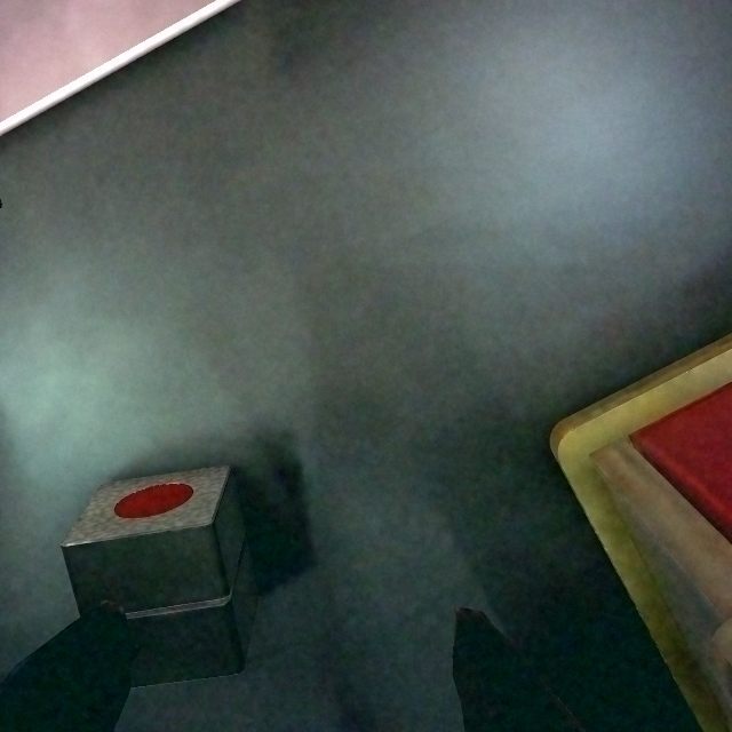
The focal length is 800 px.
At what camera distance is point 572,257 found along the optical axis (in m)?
0.21

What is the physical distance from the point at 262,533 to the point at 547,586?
8.5 centimetres

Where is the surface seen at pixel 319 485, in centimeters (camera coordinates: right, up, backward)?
(-1.3, -3.4, -22.6)

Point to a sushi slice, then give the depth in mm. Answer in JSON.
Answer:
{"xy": [149, 541], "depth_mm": 188}

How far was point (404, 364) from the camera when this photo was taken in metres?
0.22

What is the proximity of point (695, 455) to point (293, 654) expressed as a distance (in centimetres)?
13.0

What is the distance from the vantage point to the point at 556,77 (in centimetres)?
19.9

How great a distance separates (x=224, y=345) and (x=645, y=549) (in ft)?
0.40

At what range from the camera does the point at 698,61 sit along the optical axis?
198mm

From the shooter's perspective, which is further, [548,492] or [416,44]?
[548,492]

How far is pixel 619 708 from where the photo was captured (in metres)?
0.25

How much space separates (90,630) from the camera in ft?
0.47

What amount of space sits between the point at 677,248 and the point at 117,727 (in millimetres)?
216

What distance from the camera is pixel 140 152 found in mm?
202

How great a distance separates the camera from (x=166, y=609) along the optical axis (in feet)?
0.64

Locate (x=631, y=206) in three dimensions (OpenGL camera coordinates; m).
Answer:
(0.069, 0.041, -0.207)

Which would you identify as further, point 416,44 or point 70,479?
point 70,479

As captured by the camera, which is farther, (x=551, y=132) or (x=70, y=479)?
(x=70, y=479)
